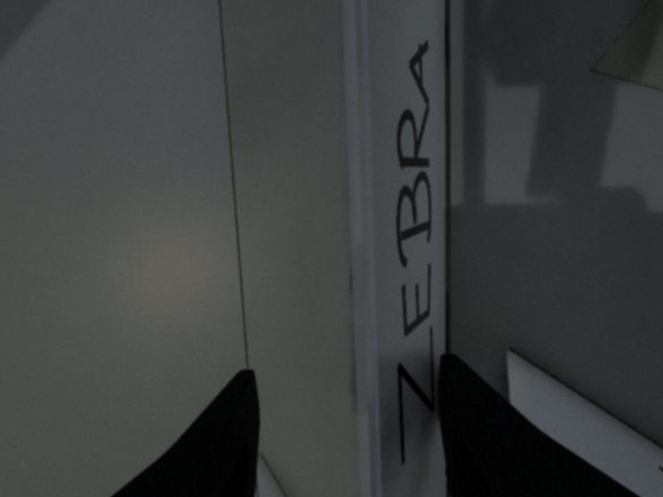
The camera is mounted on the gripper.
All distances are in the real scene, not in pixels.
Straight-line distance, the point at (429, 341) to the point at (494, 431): three centimetres.
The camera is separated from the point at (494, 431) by eight centimetres.
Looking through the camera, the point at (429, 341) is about eleven centimetres away.
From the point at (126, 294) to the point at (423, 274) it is thirteen centimetres.
